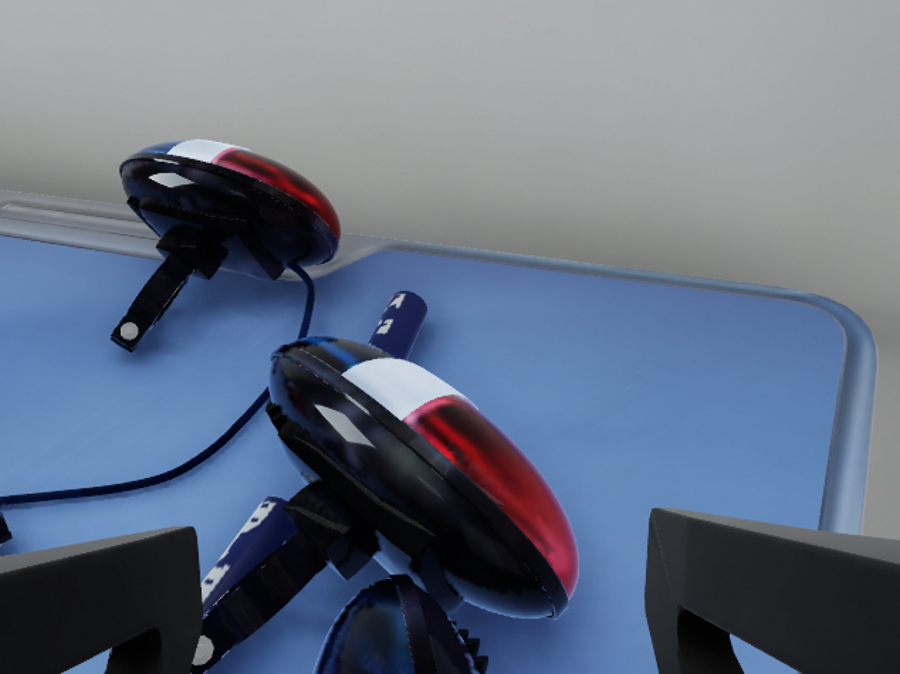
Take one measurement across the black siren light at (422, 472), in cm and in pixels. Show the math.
Real size ≈ 4.5 cm
Edges: (388, 571), (452, 387)
Size in the image = √((452 − 388)² + (571 − 387)²) = 195 px
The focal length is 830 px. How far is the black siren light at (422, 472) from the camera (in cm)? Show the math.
Distance = focal length × real size / size in the image = 830 × 4.5 / 195 = 19.2 cm
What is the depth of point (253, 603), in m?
0.182
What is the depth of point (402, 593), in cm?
16.0
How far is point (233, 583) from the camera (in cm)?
20.8
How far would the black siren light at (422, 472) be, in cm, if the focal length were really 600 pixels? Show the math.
Distance = focal length × real size / size in the image = 600 × 4.5 / 195 = 13.8 cm
